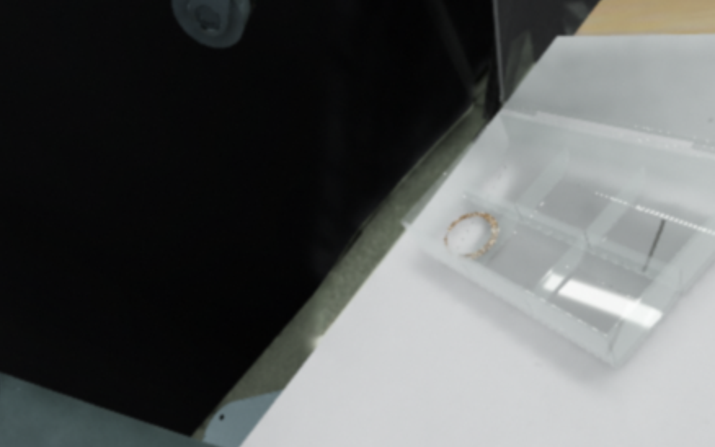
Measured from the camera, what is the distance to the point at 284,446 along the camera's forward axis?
1.124 ft

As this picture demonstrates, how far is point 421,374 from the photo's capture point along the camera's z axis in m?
0.32

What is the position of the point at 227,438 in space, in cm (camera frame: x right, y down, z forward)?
(-27.1, 45.4, 88.8)

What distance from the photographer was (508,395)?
281 millimetres

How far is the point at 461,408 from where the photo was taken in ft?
0.95

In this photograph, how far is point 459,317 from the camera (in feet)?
1.10

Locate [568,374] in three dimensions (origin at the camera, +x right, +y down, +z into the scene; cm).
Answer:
(13.1, 9.6, 27.1)

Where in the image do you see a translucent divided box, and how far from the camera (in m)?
(573, 209), 0.343 m

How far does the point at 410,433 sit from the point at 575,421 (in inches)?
4.17

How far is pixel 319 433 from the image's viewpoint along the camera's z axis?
33.5 centimetres

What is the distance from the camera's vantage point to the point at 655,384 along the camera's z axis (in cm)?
24.4

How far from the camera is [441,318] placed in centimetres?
34.3
